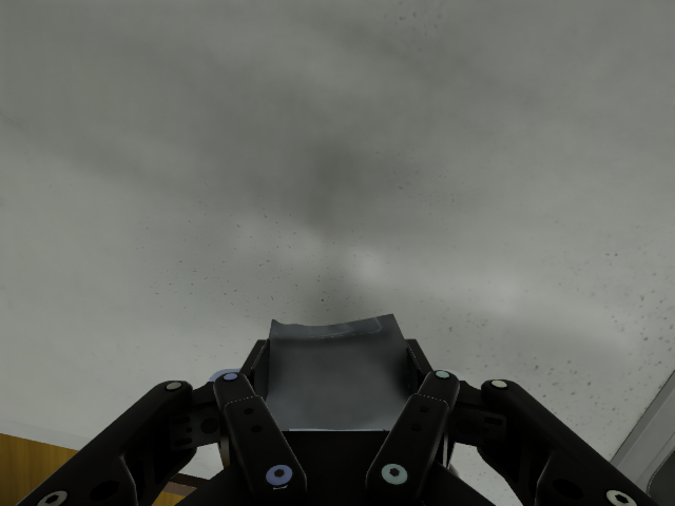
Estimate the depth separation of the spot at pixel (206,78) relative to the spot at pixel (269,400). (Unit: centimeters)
It's 6.2 centimetres farther away.
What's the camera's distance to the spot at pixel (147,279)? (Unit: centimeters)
27.3 centimetres or so.
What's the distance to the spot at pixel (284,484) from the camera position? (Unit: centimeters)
Roughly 7.7 centimetres.
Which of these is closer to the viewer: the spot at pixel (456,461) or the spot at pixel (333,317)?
The spot at pixel (333,317) is closest.
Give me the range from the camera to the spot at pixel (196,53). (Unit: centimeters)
Roughly 22.0 centimetres.
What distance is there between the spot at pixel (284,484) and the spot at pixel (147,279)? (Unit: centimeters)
Just about 24.0 centimetres.
